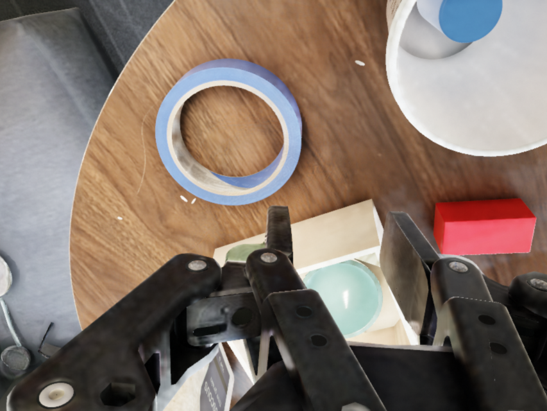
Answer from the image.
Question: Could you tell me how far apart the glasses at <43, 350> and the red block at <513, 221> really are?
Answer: 139.2cm.

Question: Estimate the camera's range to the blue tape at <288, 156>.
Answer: 31.7cm.

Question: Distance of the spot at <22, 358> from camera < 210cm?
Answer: Yes.

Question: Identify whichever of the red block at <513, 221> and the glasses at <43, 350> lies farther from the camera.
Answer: The glasses.

